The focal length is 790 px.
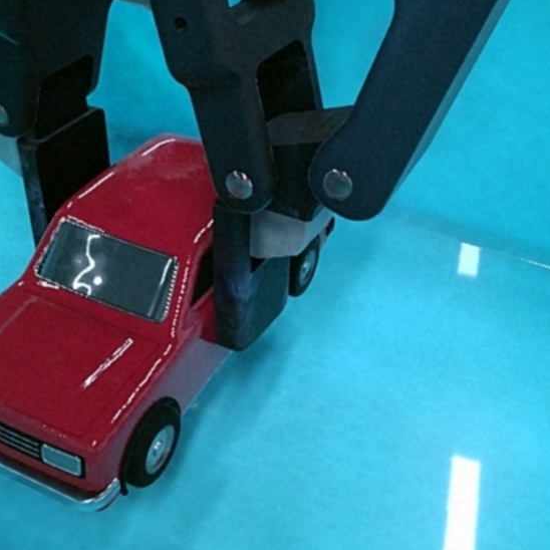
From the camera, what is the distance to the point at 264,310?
0.562ft

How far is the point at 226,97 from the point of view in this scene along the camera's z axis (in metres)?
0.131

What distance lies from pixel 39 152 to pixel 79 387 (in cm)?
5.3

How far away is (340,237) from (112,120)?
11.1cm

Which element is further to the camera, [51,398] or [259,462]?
[259,462]

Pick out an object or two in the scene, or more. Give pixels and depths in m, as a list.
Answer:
- red toy car (51,370): 0.146 m

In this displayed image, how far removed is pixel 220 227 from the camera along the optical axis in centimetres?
15.1

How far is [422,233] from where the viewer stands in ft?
0.881

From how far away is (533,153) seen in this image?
0.244 metres

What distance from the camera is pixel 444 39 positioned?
110 millimetres

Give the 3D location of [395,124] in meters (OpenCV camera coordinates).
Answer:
(0.018, -0.023, 0.120)

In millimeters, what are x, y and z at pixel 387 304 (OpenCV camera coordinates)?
(34, 9, 238)

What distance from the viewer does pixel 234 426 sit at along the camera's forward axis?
198mm

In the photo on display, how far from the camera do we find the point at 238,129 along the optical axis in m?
0.134

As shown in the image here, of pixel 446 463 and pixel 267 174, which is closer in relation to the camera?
pixel 267 174

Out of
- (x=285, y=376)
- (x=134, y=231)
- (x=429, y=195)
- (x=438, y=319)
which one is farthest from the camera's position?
(x=429, y=195)

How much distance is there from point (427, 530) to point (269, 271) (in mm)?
68
